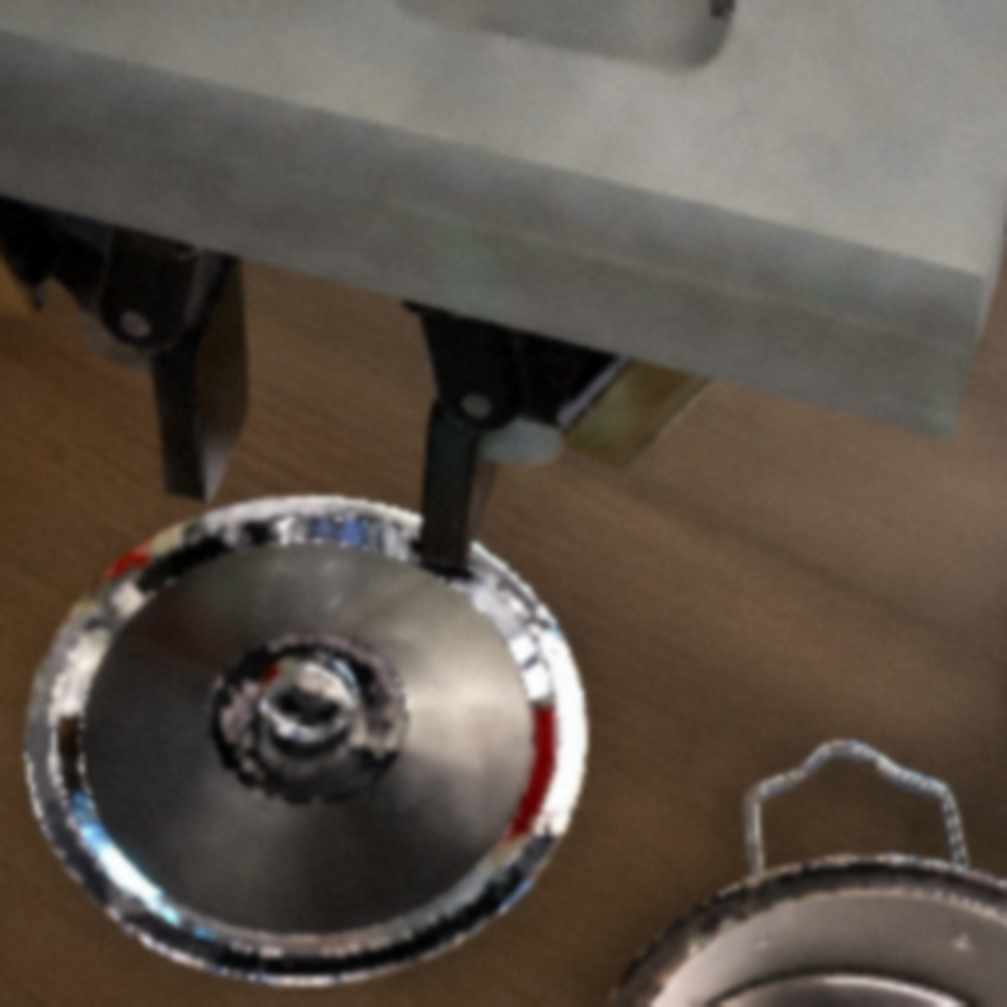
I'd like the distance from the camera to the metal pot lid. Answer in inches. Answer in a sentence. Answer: Judging by eye, the metal pot lid is 14.3 inches from the camera.
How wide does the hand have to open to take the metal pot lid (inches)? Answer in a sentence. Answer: The real width of the metal pot lid is roughly 3.9 inches.
